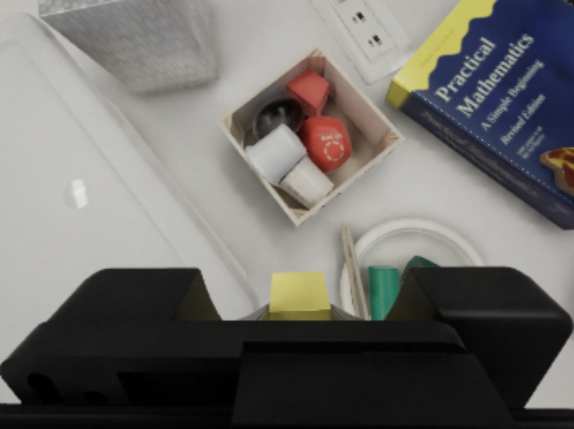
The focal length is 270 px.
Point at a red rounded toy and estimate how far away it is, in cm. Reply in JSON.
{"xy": [328, 156], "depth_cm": 27.4}
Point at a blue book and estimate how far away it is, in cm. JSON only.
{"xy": [479, 67], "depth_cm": 28.1}
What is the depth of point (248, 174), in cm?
32.2
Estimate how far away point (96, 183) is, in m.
0.206
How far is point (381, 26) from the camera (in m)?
0.341
